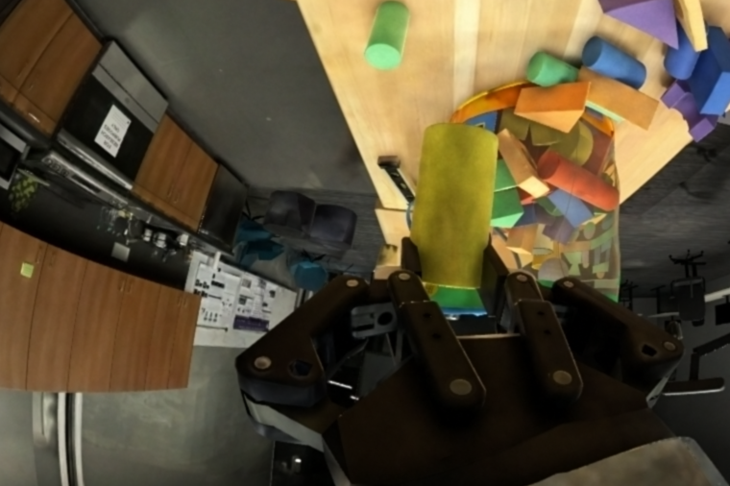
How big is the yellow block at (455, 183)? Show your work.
Physical size: about 7.3 cm
Endpoints: (442, 286), (464, 122)
Size in pixels = sqrt((464 - 442)^2 + (286 - 122)^2) = 165 px
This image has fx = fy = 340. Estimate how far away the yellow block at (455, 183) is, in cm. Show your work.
Depth = focal length * physical size / size in pixels = 340 * 7.3 / 165 = 15.0 cm
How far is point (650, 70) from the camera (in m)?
0.34
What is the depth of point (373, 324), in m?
0.12
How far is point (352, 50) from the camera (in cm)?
40.7
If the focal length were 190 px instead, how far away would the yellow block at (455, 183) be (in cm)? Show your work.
Depth = focal length * physical size / size in pixels = 190 * 7.3 / 165 = 8.4 cm
